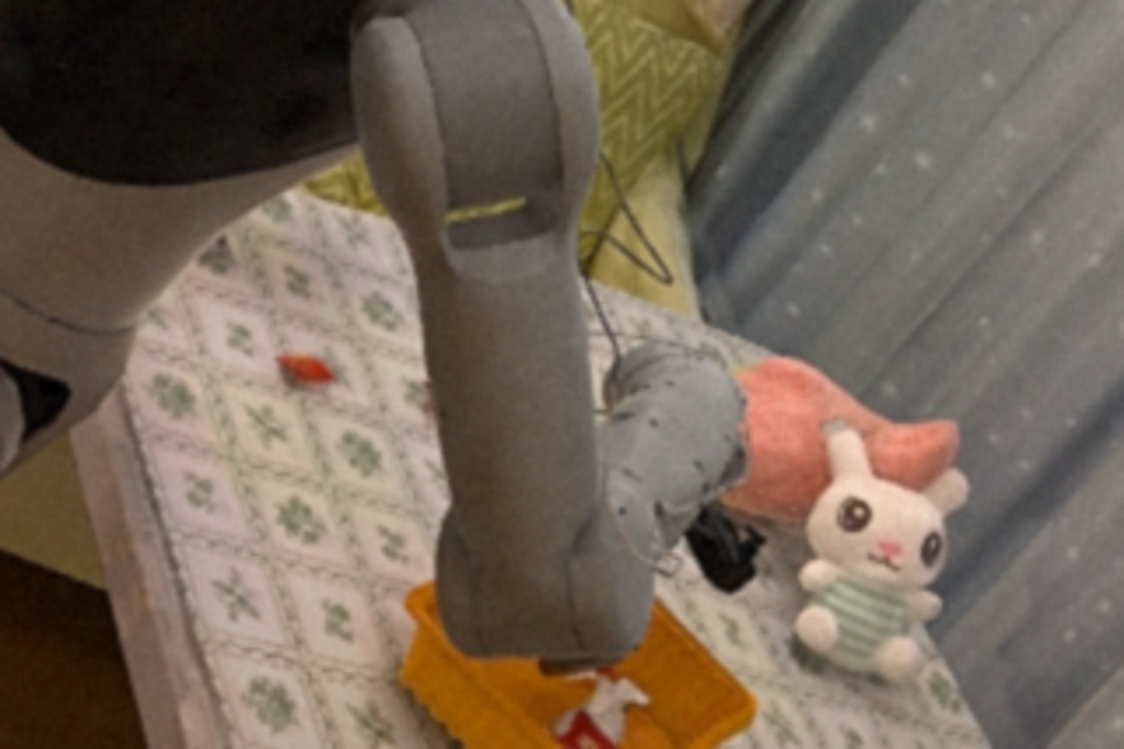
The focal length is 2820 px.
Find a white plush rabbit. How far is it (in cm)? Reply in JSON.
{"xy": [877, 593], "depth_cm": 238.5}
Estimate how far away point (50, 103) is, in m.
1.690
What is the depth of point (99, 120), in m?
1.678
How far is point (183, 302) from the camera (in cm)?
220.5
